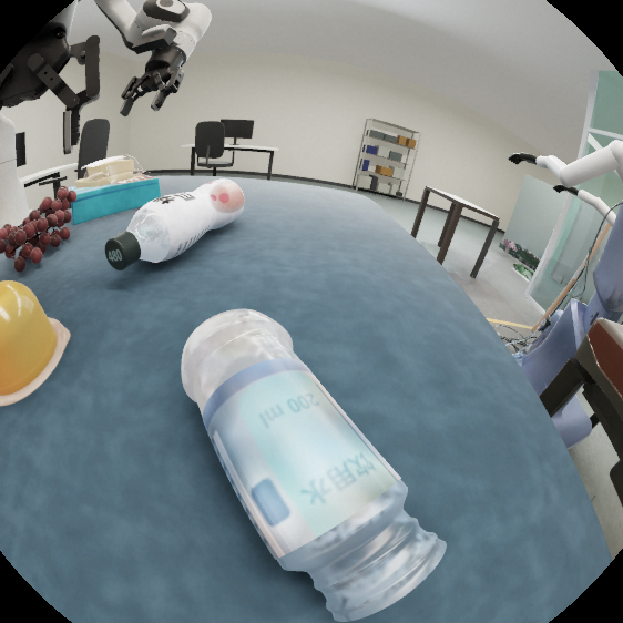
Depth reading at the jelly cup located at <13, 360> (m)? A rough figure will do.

The camera sees the jelly cup located at <13, 360> at a depth of 0.09 meters.

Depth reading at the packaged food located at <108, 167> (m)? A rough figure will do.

The camera sees the packaged food located at <108, 167> at a depth of 0.32 meters.

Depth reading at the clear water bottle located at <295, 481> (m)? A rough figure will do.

The camera sees the clear water bottle located at <295, 481> at a depth of 0.06 meters.

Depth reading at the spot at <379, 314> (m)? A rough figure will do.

The camera sees the spot at <379, 314> at a depth of 0.23 meters.

